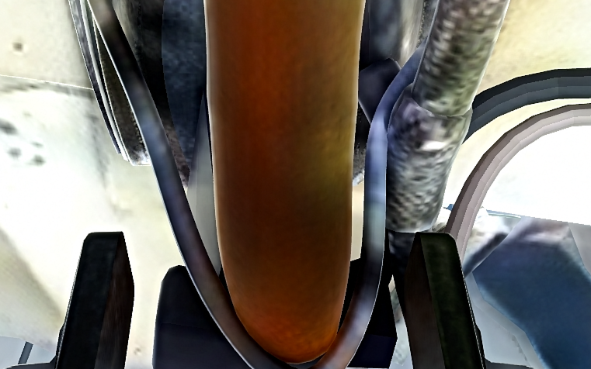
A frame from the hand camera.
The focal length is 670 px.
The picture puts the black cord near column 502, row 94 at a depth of 262 millimeters.
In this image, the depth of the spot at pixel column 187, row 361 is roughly 207 millimeters.
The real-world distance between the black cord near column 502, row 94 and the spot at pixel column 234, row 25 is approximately 168 millimeters.
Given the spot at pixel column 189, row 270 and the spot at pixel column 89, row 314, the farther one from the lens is the spot at pixel column 189, row 270.
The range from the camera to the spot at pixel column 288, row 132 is 132 millimeters.
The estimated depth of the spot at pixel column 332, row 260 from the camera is 159 millimeters.
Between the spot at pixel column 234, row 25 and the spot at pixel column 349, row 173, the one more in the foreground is the spot at pixel column 234, row 25.
